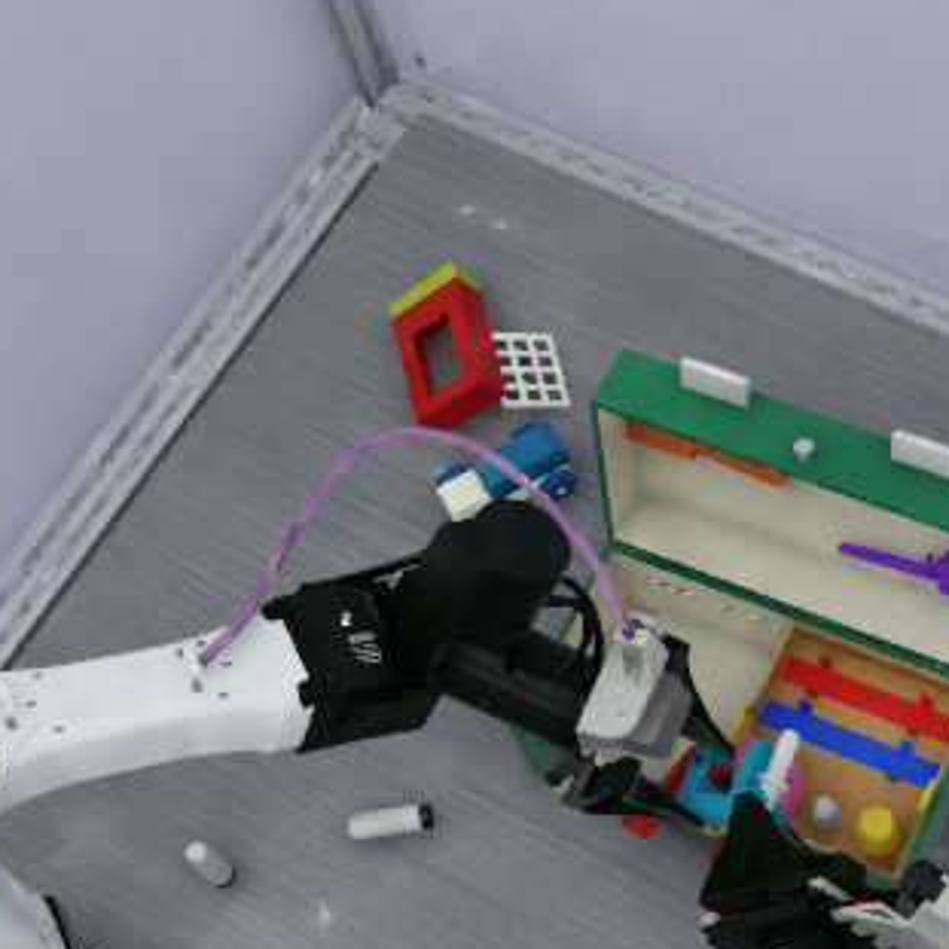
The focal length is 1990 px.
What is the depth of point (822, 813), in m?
1.269
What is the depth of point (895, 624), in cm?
131.0
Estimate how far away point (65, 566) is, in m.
1.531
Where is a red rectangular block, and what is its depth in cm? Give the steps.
Location: (456, 291)
Edge pixels: (458, 268), (491, 405)
Apparent size = √((491 - 458)² + (405 - 268)²) = 141 px
Real size ≈ 11.2 cm
Depth = focal length · real size / apparent size = 1990 · 11.2 / 141 = 158.1 cm
